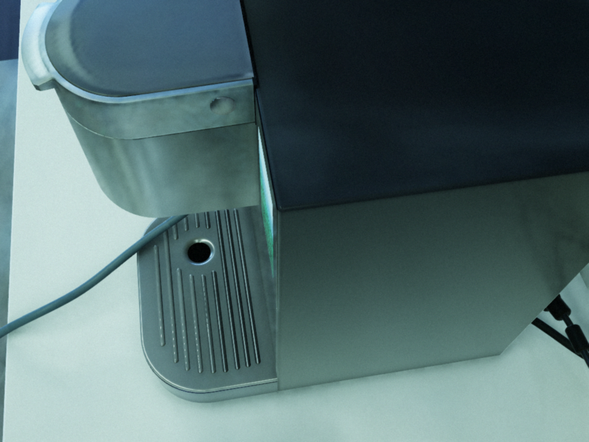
Estimate how far from the lens the surface at (8, 246) is.
[1] 1616 mm
[2] 1110 mm
[3] 762 mm
[4] 2353 mm
1

Let me know how far beyond the surface at (282, 350) the blue cable near (164, 224) sits along the viewing direction.
[1] 12 mm
[2] 123 mm
[3] 57 mm
[4] 26 mm
2

How much distance lies between the blue cable near (164, 224) and the surface at (532, 178), point to point?
[1] 231 mm
[2] 382 mm
2

Is the surface at (202, 154) located more distant from the camera compared to the surface at (532, 178)?
[1] Yes
[2] No
1

Which is farther out, the surface at (46, 200) or the surface at (346, 252)?
[1] the surface at (46, 200)
[2] the surface at (346, 252)
1

